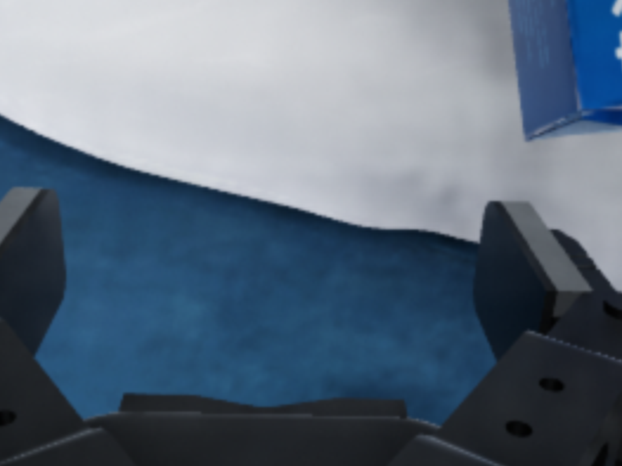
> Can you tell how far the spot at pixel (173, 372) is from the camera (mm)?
339 millimeters
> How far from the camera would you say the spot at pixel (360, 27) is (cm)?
32.8 centimeters
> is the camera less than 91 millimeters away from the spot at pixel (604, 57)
no
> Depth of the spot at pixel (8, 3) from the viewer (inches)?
12.6 inches
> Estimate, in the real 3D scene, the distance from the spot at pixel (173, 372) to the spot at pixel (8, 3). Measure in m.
0.158 meters
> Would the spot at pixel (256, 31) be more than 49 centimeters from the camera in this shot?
no
